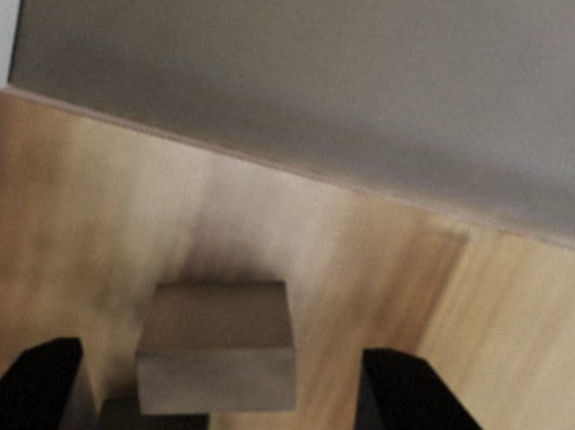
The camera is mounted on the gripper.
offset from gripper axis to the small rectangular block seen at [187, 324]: 0.01 metres to the left, then 0.01 metres up.
